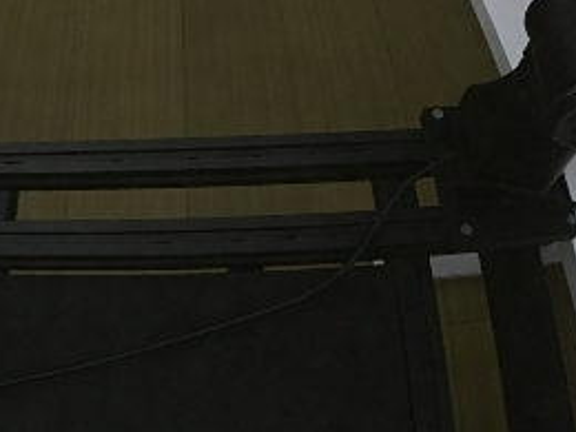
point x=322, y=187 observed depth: 1.4 meters
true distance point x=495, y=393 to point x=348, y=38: 0.9 meters
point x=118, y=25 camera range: 1.6 meters
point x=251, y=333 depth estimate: 0.5 meters
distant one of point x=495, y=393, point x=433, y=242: point x=495, y=393
